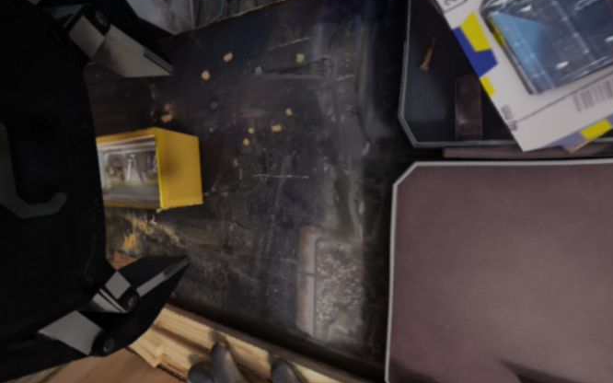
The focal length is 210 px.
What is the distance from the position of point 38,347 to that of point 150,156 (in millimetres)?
249

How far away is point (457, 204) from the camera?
165 mm

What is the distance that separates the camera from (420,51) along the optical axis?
16.7cm

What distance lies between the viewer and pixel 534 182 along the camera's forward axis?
0.148m

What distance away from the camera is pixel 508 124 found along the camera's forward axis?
122 millimetres

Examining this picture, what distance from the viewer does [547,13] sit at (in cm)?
11.3

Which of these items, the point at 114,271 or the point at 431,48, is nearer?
the point at 114,271

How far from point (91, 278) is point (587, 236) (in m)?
0.259

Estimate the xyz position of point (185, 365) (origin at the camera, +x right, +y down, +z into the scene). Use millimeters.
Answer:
(-150, 215, 256)

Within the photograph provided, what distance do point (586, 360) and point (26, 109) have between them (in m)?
0.303

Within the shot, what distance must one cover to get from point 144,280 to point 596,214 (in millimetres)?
266

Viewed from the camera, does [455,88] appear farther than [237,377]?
No

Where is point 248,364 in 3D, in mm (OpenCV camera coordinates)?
(-63, 188, 229)

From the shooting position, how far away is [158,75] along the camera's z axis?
0.118 metres

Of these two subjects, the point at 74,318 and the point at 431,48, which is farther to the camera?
the point at 431,48

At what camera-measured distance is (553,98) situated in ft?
0.383

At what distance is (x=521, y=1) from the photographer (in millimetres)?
116
